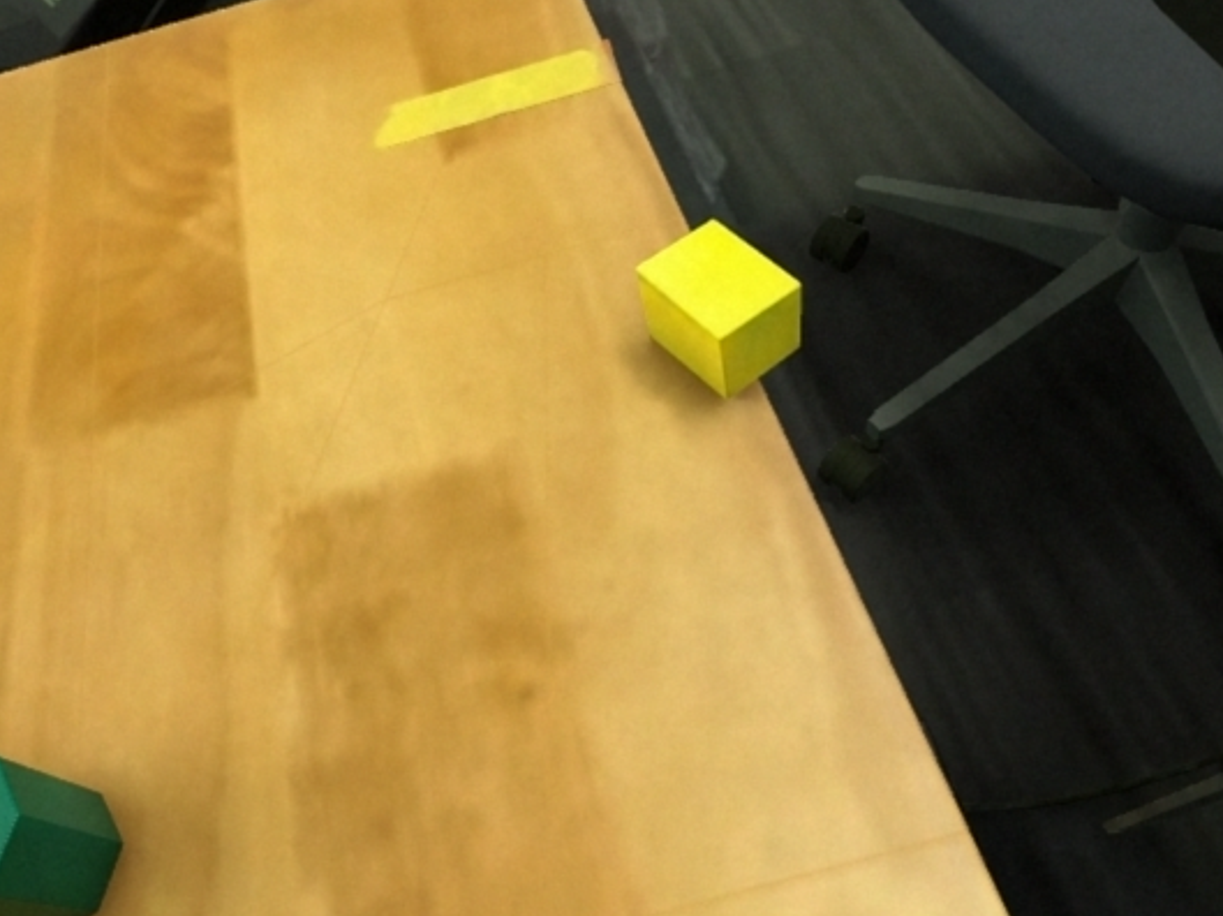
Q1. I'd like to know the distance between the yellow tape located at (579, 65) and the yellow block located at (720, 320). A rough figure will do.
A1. 17 cm

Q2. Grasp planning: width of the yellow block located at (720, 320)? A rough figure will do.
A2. 5 cm

